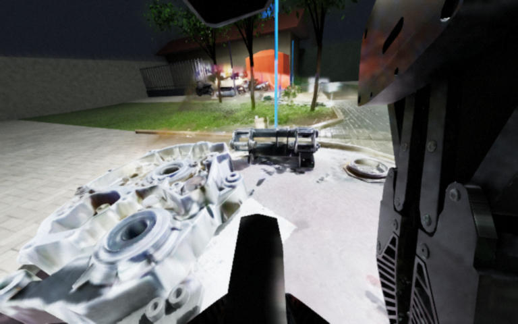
Ignoring sideways offset, the aluminium crankcase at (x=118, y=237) is ahead of the fingertips along the tool axis by 5.5 centimetres.
Ignoring sideways offset, the drum bung flange is ahead of the fingertips along the tool axis by 20.7 centimetres.
Ignoring sideways offset, the engine mount bracket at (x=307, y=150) is ahead of the fingertips along the tool axis by 27.5 centimetres.
In this image, the engine mount bracket sits on the gripper's right.
The TCP must translate sideways to align with the drum bung flange, by 18.3 centimetres to the right.
